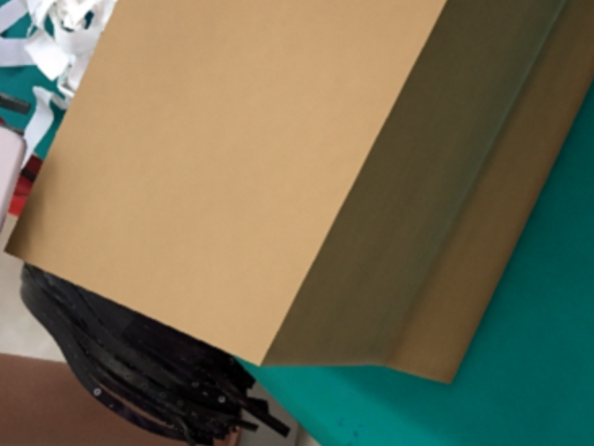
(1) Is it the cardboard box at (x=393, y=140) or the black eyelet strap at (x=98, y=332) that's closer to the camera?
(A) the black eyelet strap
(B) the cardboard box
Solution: (B) the cardboard box
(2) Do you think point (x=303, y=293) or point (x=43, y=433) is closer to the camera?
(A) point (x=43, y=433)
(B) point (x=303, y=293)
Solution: (B) point (x=303, y=293)
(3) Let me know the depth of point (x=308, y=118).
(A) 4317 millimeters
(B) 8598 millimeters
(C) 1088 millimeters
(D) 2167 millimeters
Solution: (C) 1088 millimeters
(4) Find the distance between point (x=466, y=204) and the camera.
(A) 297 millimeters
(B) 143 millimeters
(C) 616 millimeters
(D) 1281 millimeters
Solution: (D) 1281 millimeters
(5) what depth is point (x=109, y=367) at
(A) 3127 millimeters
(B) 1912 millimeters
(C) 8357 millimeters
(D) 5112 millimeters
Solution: (B) 1912 millimeters
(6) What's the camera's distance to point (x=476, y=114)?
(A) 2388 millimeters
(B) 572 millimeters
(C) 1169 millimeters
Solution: (C) 1169 millimeters
